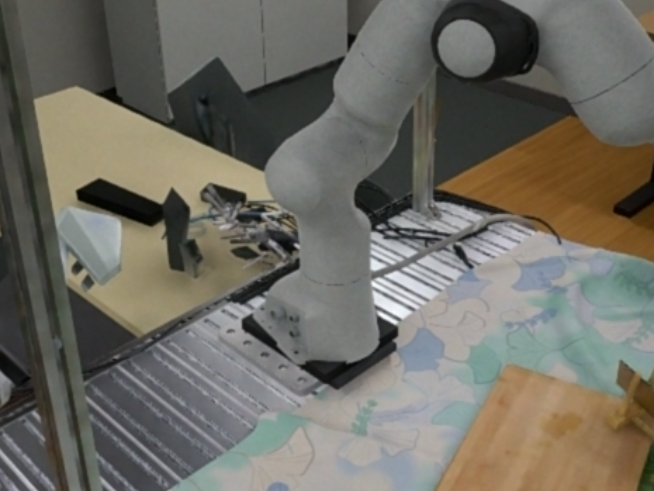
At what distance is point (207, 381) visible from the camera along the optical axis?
1.426 m

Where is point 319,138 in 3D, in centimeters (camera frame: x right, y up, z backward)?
(-1.0, 14.6, -119.4)

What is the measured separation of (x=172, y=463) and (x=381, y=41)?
2.196 feet

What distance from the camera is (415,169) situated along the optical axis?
183.0 centimetres

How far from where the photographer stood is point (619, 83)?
3.164 ft

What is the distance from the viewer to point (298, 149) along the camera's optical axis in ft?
3.851

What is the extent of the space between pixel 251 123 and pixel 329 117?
140.6 cm

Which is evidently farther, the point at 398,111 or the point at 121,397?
the point at 121,397

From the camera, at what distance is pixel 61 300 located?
63.1 cm

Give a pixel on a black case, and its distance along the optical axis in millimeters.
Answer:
[141,204], 1930 millimeters

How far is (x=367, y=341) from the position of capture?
4.584ft

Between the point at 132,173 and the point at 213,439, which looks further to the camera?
the point at 132,173

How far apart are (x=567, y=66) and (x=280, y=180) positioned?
400mm

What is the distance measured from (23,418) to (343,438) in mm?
506

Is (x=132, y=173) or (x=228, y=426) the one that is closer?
(x=228, y=426)

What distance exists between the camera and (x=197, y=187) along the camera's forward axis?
6.755ft

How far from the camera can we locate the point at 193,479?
4.086 feet

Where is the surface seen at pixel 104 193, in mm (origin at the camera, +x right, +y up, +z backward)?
(-507, 119, -1978)

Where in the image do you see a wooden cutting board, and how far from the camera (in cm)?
(557, 442), 127.5 cm
